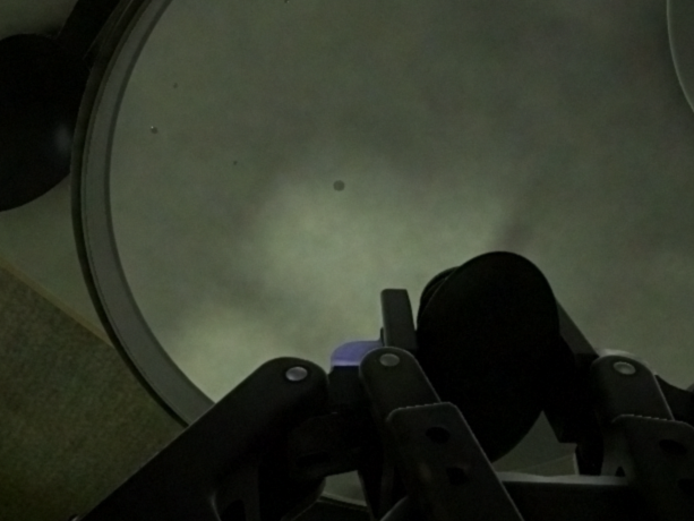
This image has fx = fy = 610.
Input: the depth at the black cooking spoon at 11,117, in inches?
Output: 12.2
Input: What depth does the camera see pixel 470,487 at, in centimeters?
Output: 8.2
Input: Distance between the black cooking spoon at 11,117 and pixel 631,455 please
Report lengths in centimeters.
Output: 32.0
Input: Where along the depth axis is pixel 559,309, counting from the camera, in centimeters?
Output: 15.2
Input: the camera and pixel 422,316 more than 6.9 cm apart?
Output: yes
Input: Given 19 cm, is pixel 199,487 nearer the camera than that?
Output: yes
